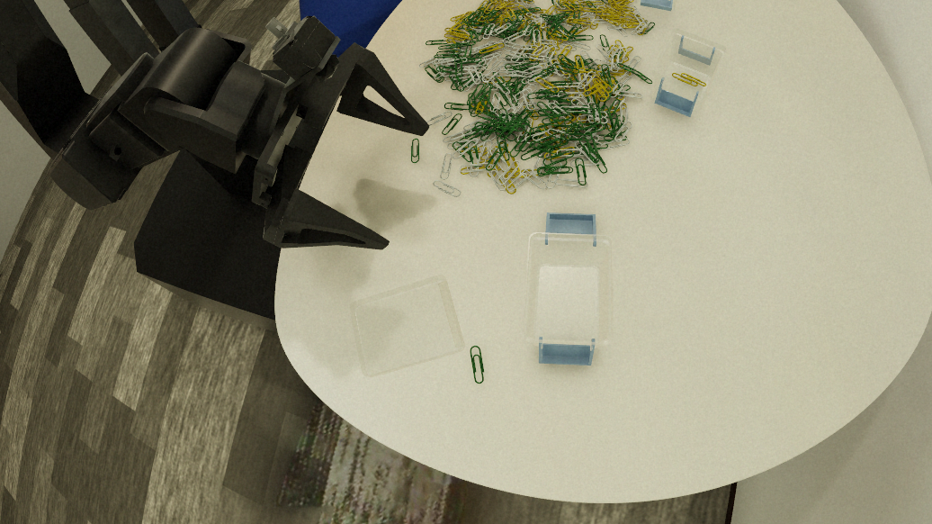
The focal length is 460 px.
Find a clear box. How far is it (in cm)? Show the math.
Location: (581, 318)
Endpoints: (566, 364), (571, 213)
Size in the image = √((571 - 566)² + (364 - 213)²) = 151 px
True size ≈ 11.2 cm
Distance from the camera = focal length · true size / size in the image = 460 · 11.2 / 151 = 34.1 cm
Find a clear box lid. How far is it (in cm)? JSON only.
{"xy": [415, 313], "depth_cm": 34.6}
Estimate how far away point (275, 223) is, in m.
0.262
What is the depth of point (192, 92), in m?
0.239
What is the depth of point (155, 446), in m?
0.850
